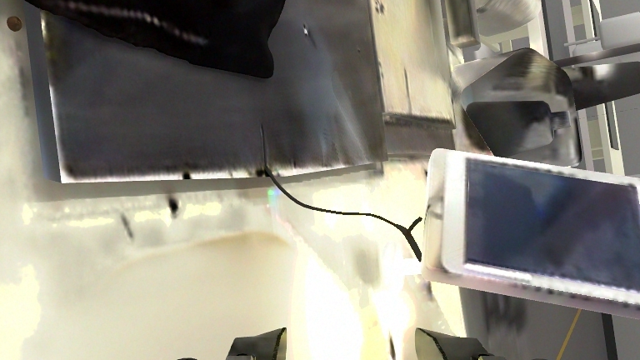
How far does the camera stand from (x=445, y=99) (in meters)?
1.003

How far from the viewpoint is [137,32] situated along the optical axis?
0.417 metres

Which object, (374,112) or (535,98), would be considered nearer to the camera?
(374,112)

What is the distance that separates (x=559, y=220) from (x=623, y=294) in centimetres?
8.9

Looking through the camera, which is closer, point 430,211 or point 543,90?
point 430,211

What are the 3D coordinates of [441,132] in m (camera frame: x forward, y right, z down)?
(0.991, 0.176, -0.070)

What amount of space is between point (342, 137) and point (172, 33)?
0.874 feet

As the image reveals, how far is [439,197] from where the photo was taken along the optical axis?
2.197 ft

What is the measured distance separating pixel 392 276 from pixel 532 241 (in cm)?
17.8

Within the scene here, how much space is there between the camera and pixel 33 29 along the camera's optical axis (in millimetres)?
365

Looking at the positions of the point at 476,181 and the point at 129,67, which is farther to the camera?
the point at 476,181

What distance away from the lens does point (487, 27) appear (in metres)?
1.214

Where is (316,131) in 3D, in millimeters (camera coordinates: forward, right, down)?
(629, -3, -45)

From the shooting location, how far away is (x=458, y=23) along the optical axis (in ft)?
3.018

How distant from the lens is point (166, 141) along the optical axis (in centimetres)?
43.8

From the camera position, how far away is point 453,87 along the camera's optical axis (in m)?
1.086

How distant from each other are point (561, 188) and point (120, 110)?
460 millimetres
